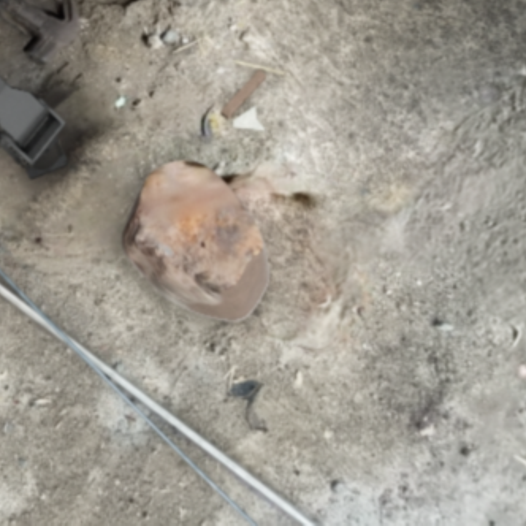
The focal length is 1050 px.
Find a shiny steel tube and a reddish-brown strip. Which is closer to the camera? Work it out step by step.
Shiny steel tube: pixel (194, 438), depth ≈ 153.3 cm
Reddish-brown strip: pixel (255, 83), depth ≈ 172.1 cm
Compare the depths: 153.3 < 172.1
Answer: shiny steel tube
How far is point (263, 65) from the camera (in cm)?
174.5
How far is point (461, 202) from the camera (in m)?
1.690
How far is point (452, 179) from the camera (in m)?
1.700
